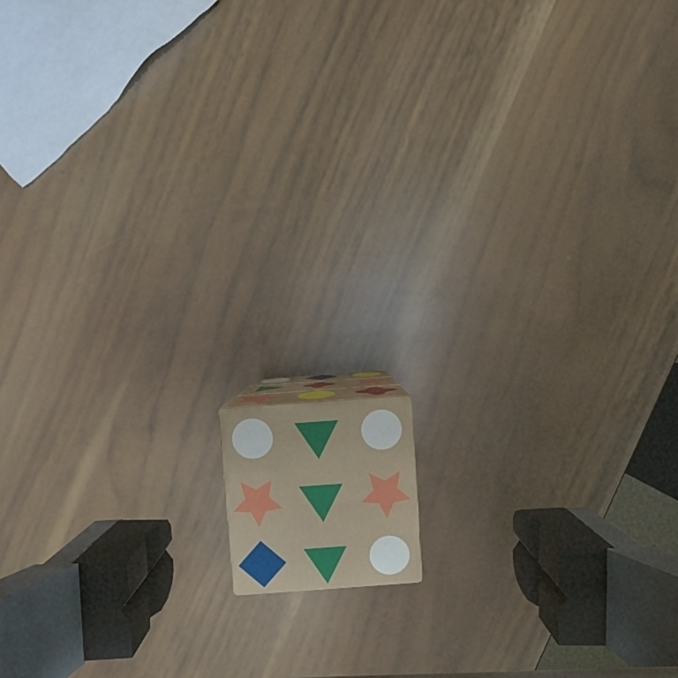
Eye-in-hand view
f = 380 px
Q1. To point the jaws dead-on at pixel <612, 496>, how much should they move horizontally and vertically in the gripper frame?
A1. It's 0.120 m to the right and 0.029 m down.

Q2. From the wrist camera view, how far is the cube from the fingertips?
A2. 0.029 m from the fingertips.

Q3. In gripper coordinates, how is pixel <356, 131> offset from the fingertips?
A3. 0.007 m to the right, 0.128 m up and 0.082 m forward.

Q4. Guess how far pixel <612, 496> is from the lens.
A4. Depth: 0.169 m.

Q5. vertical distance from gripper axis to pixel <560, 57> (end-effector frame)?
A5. Nudge it 0.159 m up.

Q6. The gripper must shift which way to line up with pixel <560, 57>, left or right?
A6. Right, judging by the image.

